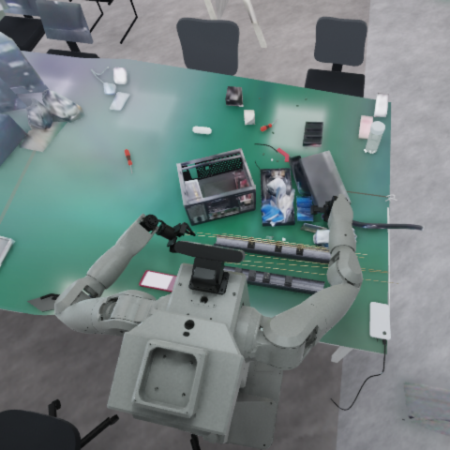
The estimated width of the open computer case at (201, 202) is 0.36 m.
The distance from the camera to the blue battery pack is 1.85 m.
